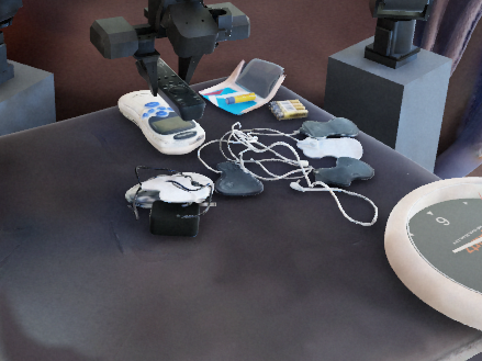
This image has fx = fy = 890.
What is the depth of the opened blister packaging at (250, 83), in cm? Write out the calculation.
Physical size ≈ 10.6 cm
Opposite edges: (218, 107), (277, 64)
Size in pixels = √((277 - 218)² + (107 - 64)²) = 73 px
Depth = focal length · physical size / size in pixels = 890 · 10.6 / 73 = 129.2 cm
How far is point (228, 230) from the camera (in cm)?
96.5
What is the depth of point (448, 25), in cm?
159.4
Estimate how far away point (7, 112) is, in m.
1.226
